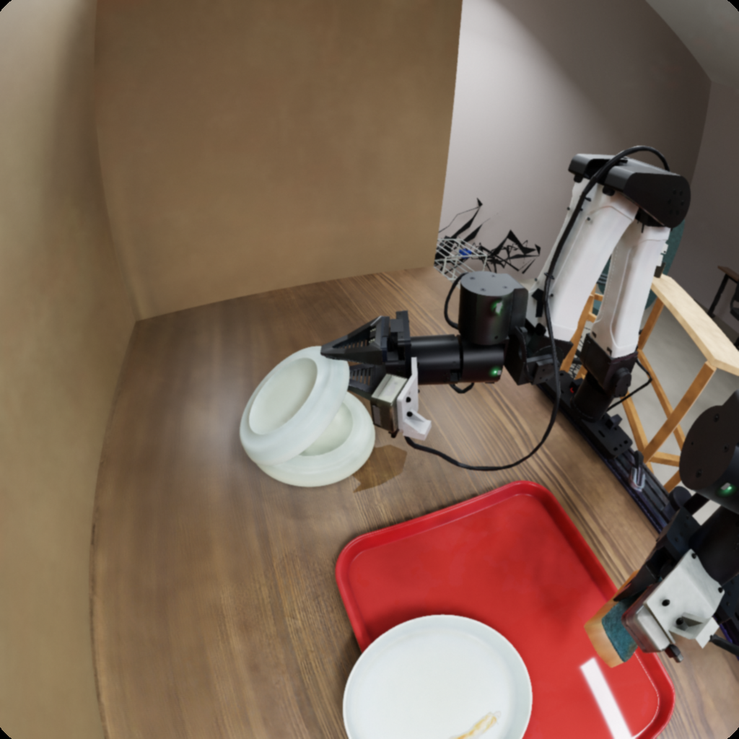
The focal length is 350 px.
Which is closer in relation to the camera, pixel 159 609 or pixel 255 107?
pixel 159 609

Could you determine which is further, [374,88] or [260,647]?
[374,88]

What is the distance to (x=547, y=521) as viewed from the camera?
0.395 metres

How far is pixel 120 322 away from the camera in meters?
0.594

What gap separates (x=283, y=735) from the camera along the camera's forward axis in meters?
0.196

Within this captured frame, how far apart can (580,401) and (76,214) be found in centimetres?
87.4

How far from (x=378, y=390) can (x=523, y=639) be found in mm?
316

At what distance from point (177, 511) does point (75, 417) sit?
0.639 feet

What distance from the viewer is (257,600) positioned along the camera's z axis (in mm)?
307

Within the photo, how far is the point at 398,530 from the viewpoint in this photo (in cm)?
37.3

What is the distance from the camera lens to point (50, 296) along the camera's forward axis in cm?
32.4

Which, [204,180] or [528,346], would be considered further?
[204,180]

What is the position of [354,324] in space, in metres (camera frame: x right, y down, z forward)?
(-0.030, -0.093, 0.724)

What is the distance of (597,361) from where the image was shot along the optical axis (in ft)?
1.445

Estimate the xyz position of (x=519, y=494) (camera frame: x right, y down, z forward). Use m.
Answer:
(0.202, 0.168, 0.428)

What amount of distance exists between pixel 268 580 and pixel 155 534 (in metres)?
0.154

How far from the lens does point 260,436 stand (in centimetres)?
41.4
